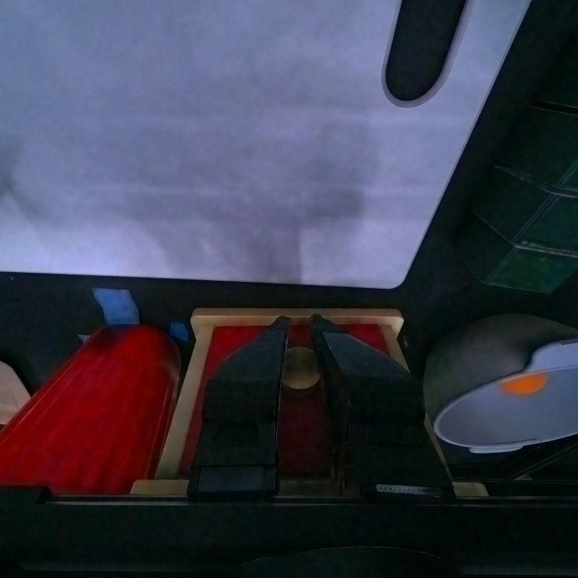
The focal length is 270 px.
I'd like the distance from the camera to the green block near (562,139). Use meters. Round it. 0.10 m
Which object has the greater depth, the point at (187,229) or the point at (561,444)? the point at (561,444)
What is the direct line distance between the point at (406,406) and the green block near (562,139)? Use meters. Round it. 0.11 m
